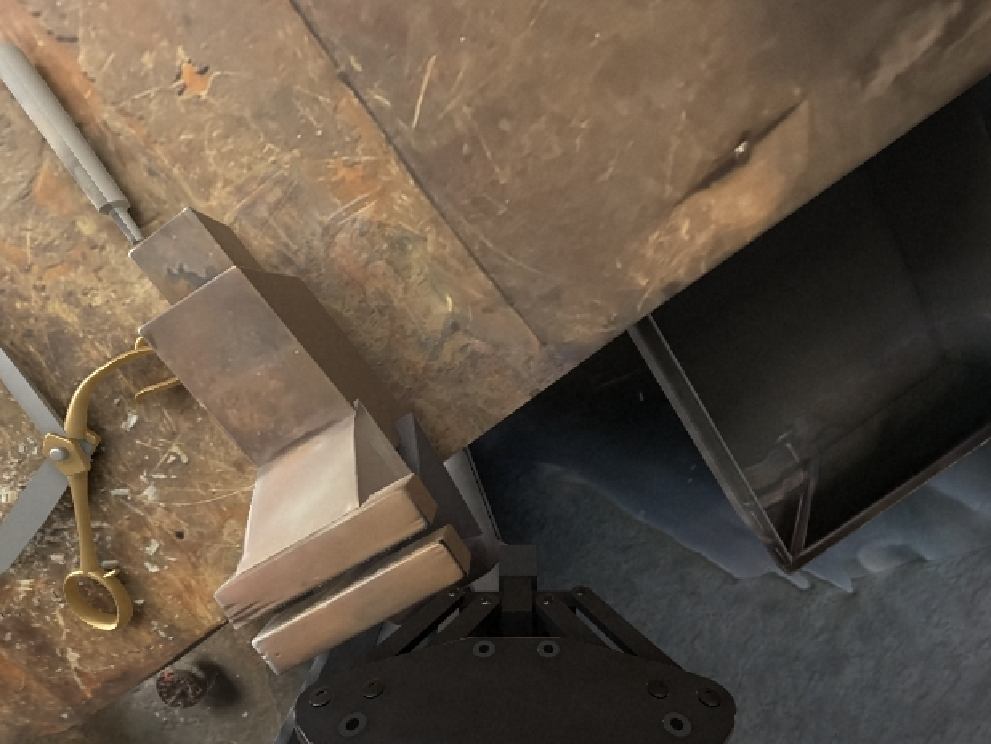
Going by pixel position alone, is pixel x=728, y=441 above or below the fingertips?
In the 2D image, pixel x=728, y=441 is above the fingertips.
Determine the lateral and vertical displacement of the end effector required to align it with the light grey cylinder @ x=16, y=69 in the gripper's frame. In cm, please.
Needs 29.2 centimetres to the left and 20.9 centimetres up to point at the light grey cylinder @ x=16, y=69.
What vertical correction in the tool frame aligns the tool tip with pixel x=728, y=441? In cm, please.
The up/down move of the end effector in its own frame that lines it up with pixel x=728, y=441 is 8.4 centimetres down.
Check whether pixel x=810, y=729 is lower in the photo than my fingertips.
Yes.
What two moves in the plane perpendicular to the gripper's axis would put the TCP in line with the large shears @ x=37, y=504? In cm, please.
To line the gripper up with the large shears @ x=37, y=504 in its own frame, it should move 35.5 centimetres to the left and 6.2 centimetres down.
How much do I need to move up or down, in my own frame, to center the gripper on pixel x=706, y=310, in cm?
I'd say 6.3 centimetres up.
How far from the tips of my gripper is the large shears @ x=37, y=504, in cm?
Roughly 39.4 centimetres.
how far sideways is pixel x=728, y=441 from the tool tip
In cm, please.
24.1 centimetres to the right, more or less.
